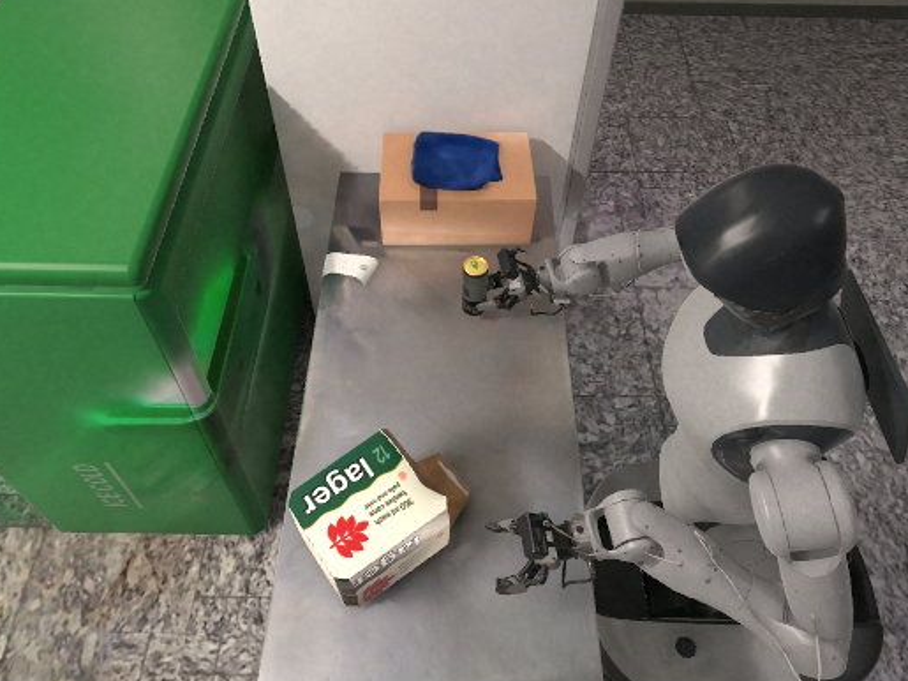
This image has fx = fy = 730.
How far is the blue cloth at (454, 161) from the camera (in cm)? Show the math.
Real size ≈ 22.0 cm
Edges: (411, 158), (498, 165)
Apparent size = √((498 − 411)² + (165 − 158)²) = 87 px
Distance = focal length × real size ÷ apparent size = 730 × 22.0 ÷ 87 = 184.6 cm
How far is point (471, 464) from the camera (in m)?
1.51
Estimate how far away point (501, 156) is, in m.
1.88
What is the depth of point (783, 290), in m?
0.94
